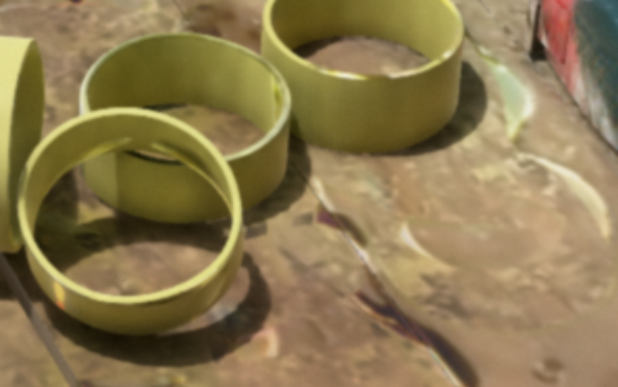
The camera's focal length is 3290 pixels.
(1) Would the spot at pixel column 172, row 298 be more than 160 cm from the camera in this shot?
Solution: nope
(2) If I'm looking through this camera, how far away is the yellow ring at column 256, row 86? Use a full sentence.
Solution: The distance between the lens and the yellow ring at column 256, row 86 is 83.0 cm.
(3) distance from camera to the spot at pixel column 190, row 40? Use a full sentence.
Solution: The range from the camera to the spot at pixel column 190, row 40 is 83.0 cm.
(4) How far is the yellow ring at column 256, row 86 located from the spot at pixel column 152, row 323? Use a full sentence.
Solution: Going straight from the yellow ring at column 256, row 86 to the spot at pixel column 152, row 323 covers 8.8 cm.
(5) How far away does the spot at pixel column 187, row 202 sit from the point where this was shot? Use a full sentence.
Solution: The depth at the spot at pixel column 187, row 202 is 80.1 cm.
